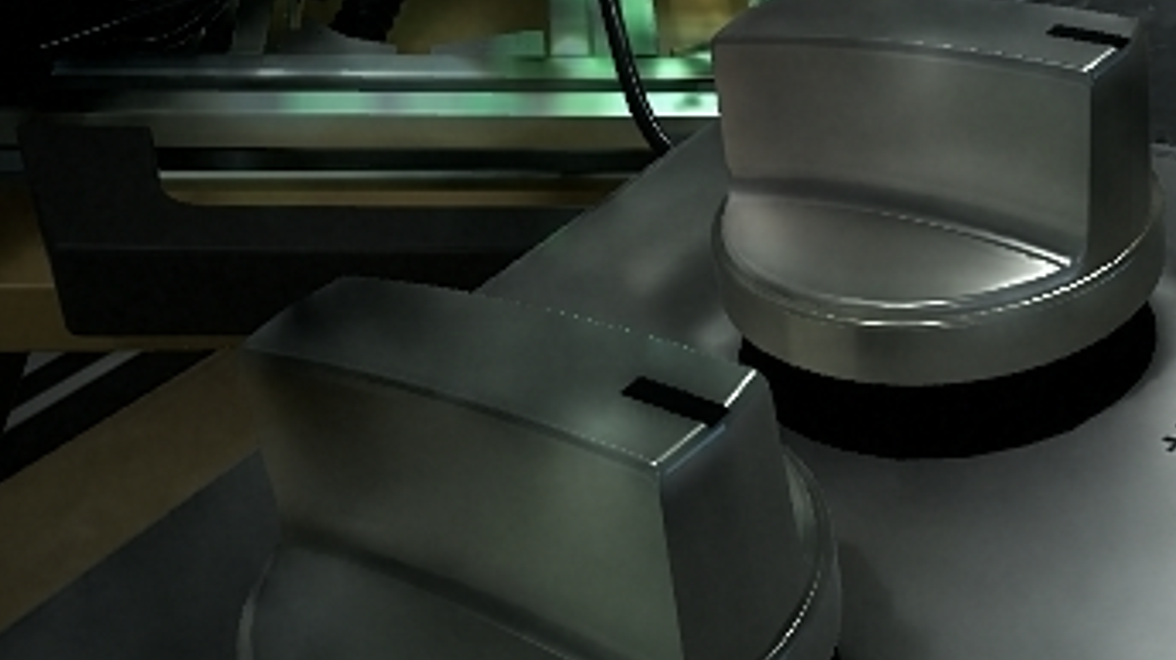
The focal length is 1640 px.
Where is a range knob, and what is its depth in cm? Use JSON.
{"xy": [904, 141], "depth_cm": 18.2}
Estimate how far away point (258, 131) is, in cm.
50.5
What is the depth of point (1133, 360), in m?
0.193
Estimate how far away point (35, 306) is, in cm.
47.7
